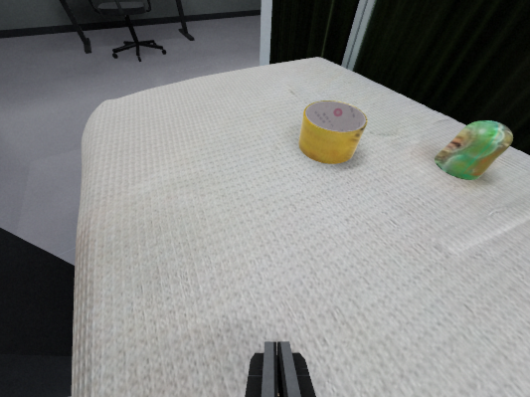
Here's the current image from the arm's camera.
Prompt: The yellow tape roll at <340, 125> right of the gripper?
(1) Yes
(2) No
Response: 1

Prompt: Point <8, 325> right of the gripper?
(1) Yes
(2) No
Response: 2

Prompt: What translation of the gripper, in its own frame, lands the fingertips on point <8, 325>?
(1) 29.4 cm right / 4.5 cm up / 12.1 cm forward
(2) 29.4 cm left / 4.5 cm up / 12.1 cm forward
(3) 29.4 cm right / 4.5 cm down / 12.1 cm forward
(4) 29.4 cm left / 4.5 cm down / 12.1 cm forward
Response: 4

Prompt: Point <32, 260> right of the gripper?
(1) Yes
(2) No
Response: 2

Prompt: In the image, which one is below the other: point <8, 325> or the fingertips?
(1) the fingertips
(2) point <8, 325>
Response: 1

